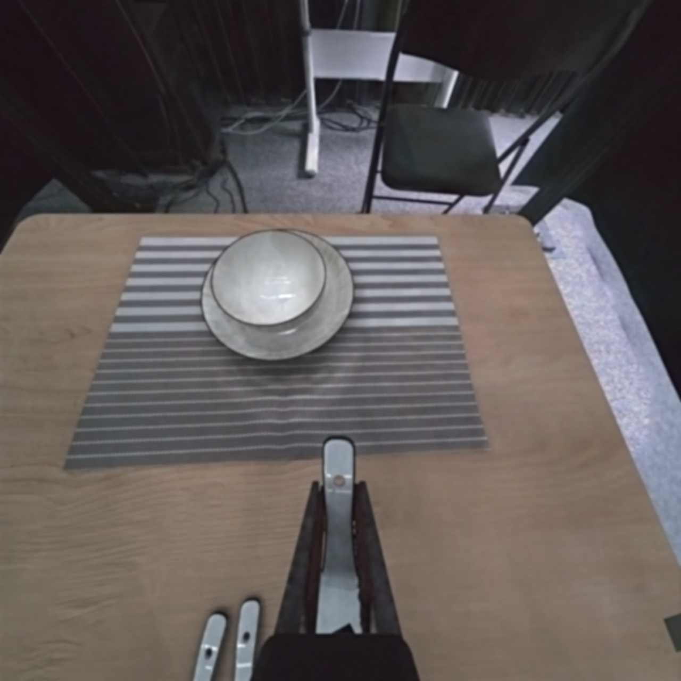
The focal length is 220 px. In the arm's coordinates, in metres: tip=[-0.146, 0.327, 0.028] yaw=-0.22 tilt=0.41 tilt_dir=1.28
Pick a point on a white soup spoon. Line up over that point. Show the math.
White soup spoon: pixel (215, 641)
Spot straight below the gripper: (336, 460)
Offset right in the image ≈ -0.098 m
Offset up in the image ≈ -0.130 m
Image right, in the arm's axes = (cos(yaw), sin(yaw)) = (cos(-0.22), sin(-0.22)) = (0.976, -0.218)
Image up, in the arm's axes = (-sin(yaw), cos(yaw)) = (0.218, 0.976)
Move = offset right * image right + offset up * image up = -0.098 * (0.976, -0.218) + (-0.130) * (0.218, 0.976) = (-0.124, -0.106) m
Goal = tip + move = (-0.146, 0.327) + (-0.124, -0.106) = (-0.270, 0.221) m
Distance to move = sqrt((-0.124)^2 + (-0.106)^2) = 0.163 m
Lined up before the move (within 0.02 m)? 0.163 >= 0.02, so no
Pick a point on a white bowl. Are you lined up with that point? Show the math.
White bowl: pixel (271, 288)
Spot straight below the gripper: (336, 460)
Offset right in the image ≈ -0.084 m
Offset up in the image ≈ 0.198 m
Image right, in the arm's axes = (cos(yaw), sin(yaw)) = (cos(-0.22), sin(-0.22)) = (0.976, -0.218)
Image up, in the arm's axes = (-sin(yaw), cos(yaw)) = (0.218, 0.976)
Move = offset right * image right + offset up * image up = -0.084 * (0.976, -0.218) + 0.198 * (0.218, 0.976) = (-0.039, 0.212) m
Goal = tip + move = (-0.146, 0.327) + (-0.039, 0.212) = (-0.185, 0.539) m
Distance to move = sqrt((-0.039)^2 + 0.212^2) = 0.216 m
Lined up (within 0.02 m)? 0.216 >= 0.02, so no
